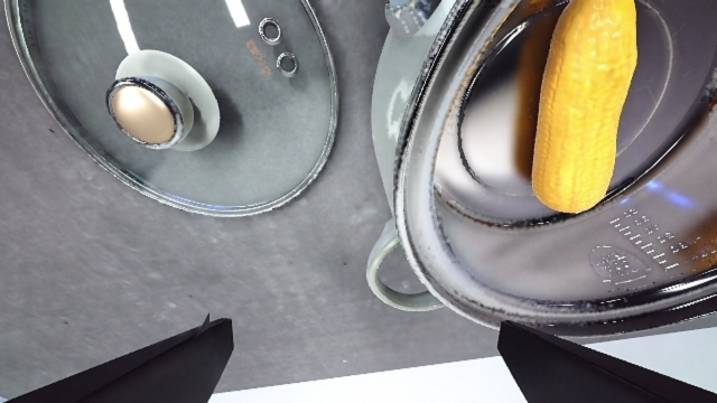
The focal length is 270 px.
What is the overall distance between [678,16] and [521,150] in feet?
0.331

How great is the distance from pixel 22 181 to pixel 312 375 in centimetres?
48.1

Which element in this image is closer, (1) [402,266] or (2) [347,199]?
(2) [347,199]

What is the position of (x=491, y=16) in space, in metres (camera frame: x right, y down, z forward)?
(0.042, -0.058, 0.083)

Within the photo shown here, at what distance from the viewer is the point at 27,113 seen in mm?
228

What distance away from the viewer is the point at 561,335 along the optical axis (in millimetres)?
170

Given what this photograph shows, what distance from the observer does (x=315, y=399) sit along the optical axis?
0.482 meters

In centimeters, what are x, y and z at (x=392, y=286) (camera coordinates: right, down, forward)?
(4.5, 11.2, 35.0)

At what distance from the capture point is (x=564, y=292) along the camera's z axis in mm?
179

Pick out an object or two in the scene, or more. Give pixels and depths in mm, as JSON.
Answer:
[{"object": "yellow corn", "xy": [596, 46], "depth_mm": 128}]

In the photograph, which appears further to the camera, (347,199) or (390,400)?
(390,400)

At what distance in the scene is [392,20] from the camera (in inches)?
4.65

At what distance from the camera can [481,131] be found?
0.183m

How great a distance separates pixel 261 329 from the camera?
1.341 ft

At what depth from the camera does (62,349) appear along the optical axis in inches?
17.58

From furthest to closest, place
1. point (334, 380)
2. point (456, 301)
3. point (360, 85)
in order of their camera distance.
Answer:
point (334, 380) → point (360, 85) → point (456, 301)

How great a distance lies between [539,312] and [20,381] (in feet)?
2.911

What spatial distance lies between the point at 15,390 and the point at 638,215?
40.61 inches
